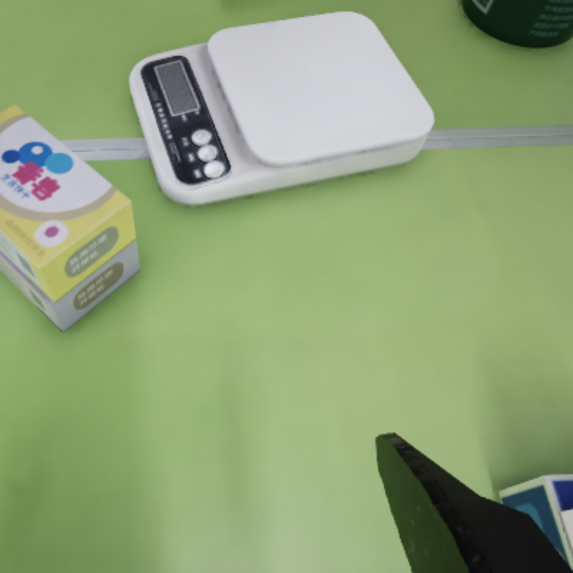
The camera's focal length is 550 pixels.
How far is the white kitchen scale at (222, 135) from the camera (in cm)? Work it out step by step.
True size ≈ 19.2 cm
Edge pixels: (143, 130), (411, 77)
Size in the image = sqrt((411 - 143)^2 + (130 - 77)^2) = 273 px
Depth = focal length * true size / size in the image = 550 * 19.2 / 273 = 38.7 cm
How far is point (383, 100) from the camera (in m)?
0.374
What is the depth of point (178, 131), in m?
0.370
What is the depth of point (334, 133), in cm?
35.6
